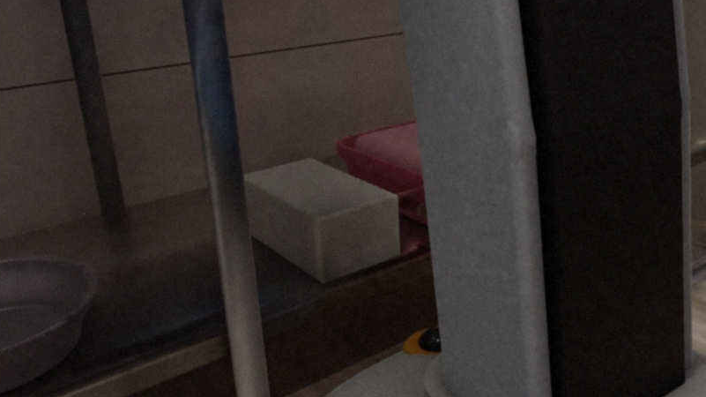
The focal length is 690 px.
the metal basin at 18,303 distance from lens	0.884m
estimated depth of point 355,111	1.473m
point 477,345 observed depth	0.557m
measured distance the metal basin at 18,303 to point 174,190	0.442m
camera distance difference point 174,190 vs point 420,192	0.345m
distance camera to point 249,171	1.369m
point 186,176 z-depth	1.298m
